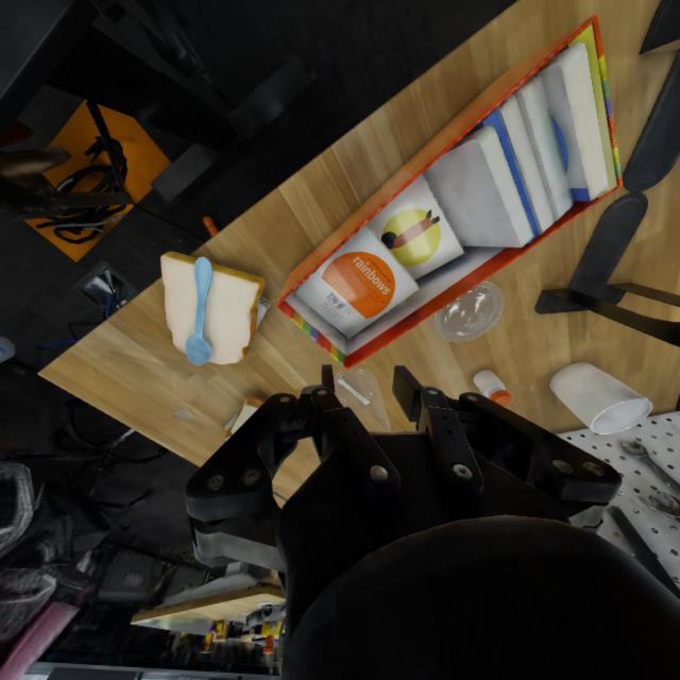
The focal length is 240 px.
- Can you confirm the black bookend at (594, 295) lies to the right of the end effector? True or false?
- True
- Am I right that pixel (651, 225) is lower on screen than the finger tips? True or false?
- False
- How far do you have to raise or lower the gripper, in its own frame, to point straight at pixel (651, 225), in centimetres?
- Up by 12.1 centimetres
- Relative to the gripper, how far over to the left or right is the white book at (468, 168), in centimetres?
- Right by 8.1 centimetres
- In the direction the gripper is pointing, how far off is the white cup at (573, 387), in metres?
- ~0.151 metres
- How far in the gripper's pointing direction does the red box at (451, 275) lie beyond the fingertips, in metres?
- ~0.092 metres
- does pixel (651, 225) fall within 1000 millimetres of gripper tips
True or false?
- True
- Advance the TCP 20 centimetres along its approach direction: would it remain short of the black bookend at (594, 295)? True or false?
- False
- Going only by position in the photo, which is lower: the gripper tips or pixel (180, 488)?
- Pixel (180, 488)
